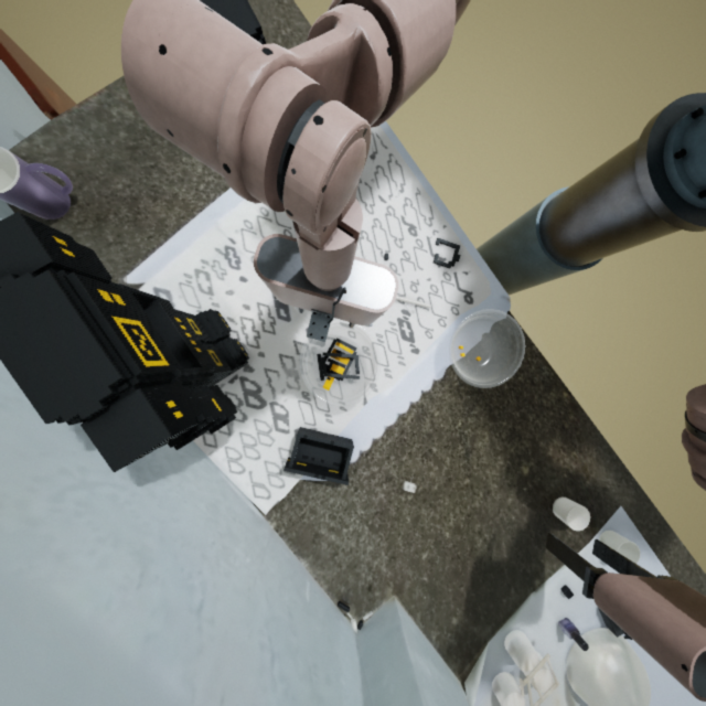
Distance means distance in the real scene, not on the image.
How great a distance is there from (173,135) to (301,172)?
2.85 inches

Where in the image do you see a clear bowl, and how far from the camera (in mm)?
(495, 343), 577 mm

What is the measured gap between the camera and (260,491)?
0.539 m

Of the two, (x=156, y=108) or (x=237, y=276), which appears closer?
(x=156, y=108)

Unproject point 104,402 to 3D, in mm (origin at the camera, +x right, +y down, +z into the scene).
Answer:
(-216, 43, 236)

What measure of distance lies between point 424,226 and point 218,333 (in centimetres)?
46.5

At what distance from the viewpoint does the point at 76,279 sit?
0.246 meters

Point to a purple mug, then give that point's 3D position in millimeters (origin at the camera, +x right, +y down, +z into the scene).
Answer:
(34,199), at (-536, -259, 458)

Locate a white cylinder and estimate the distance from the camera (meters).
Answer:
[565,510], 0.560 meters

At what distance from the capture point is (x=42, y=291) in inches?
9.00

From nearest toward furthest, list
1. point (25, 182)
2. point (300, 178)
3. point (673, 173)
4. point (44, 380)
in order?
point (300, 178), point (44, 380), point (673, 173), point (25, 182)

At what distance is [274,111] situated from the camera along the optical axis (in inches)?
4.43

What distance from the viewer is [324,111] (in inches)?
4.53

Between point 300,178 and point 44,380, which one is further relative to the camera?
point 44,380

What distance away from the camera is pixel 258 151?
0.119 meters

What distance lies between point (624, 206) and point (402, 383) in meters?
0.449

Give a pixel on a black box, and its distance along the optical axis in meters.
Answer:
(312, 456), 0.541 meters

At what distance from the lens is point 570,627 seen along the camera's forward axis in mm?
569

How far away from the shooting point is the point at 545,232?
0.554 meters

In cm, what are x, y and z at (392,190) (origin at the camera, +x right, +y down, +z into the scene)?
(8.2, -33.9, 56.7)

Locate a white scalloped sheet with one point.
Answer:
(415,382)

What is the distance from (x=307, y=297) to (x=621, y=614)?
0.521 meters
